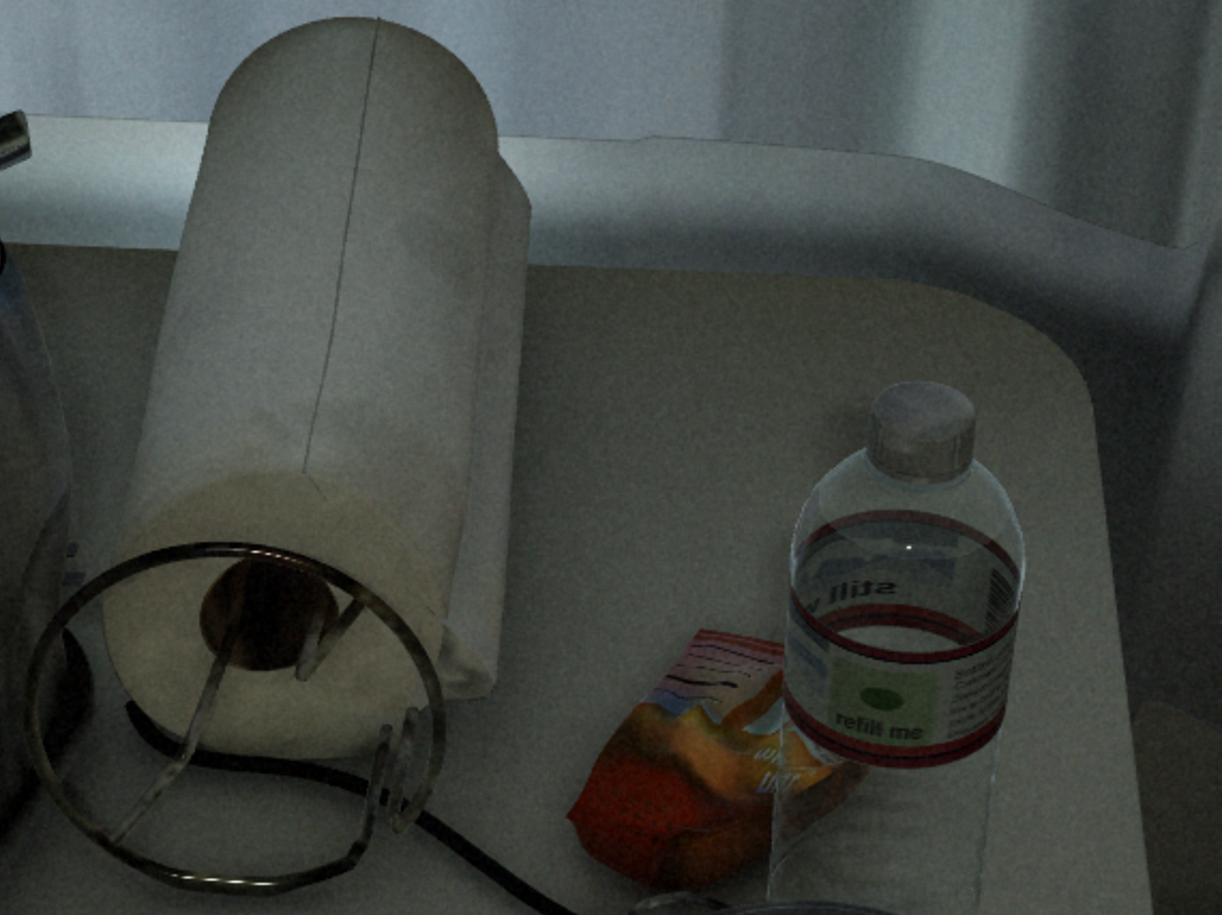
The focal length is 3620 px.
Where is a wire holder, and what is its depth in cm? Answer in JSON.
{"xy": [224, 883], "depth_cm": 109.6}
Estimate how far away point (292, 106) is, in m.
1.270
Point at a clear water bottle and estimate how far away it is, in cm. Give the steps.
Pixel: (905, 661)
Endpoints: (782, 676), (1005, 706)
Size in the image = √((1005 − 782)² + (706 − 676)²) = 225 px
True size ≈ 6.2 cm
Distance from the camera = focal length × true size / size in the image = 3620 × 6.2 / 225 = 99.8 cm
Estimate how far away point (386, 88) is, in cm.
127.7
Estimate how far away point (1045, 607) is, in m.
1.212
